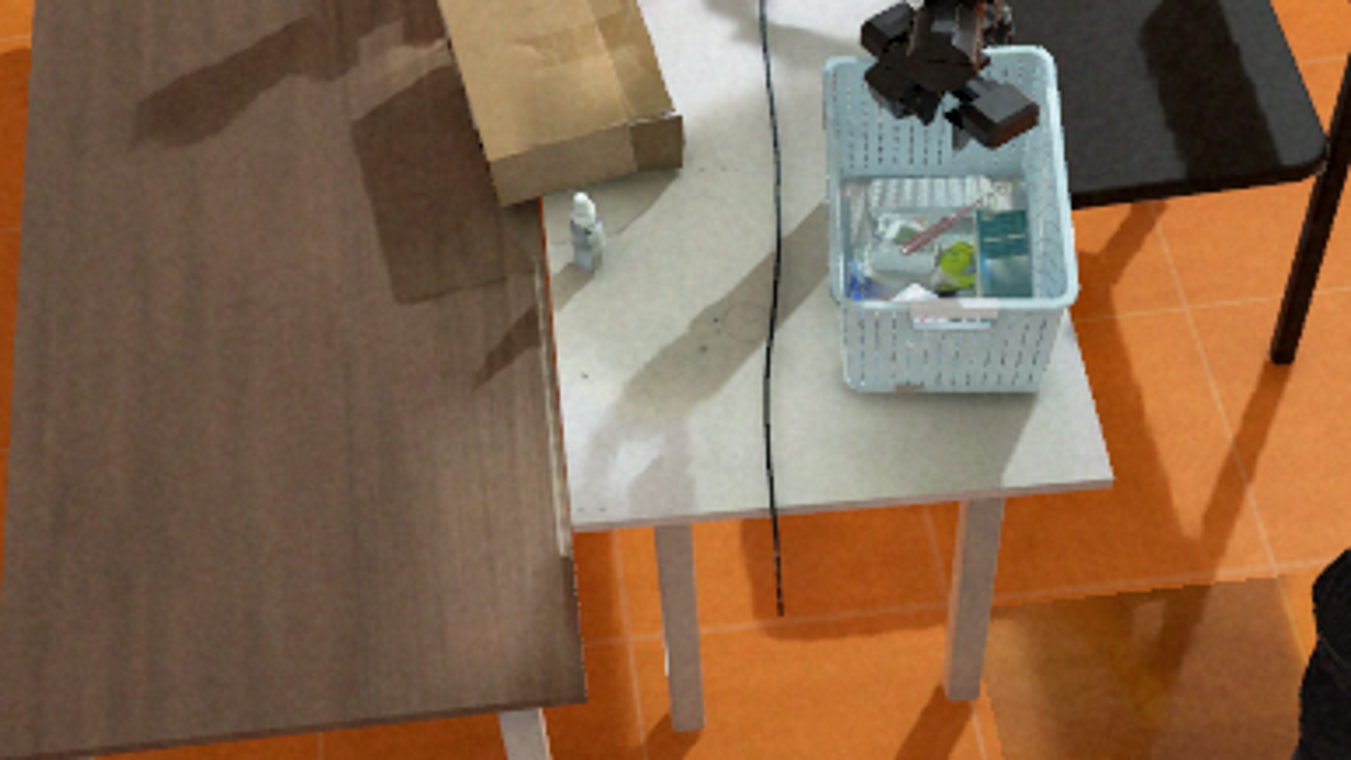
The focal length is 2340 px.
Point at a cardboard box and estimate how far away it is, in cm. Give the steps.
Location: (547, 64)
Opposite edges: (468, 104), (653, 51)
Size in pixels = sqrt((653 - 468)**2 + (104 - 51)**2) = 192 px
True size ~ 20.5 cm
Distance = focal length * true size / size in pixels = 2340 * 20.5 / 192 = 249.8 cm
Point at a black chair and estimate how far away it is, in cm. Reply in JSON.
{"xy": [1153, 5], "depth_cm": 288.5}
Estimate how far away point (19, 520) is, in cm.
236.4
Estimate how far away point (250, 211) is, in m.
2.572
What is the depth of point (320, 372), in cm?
242.3
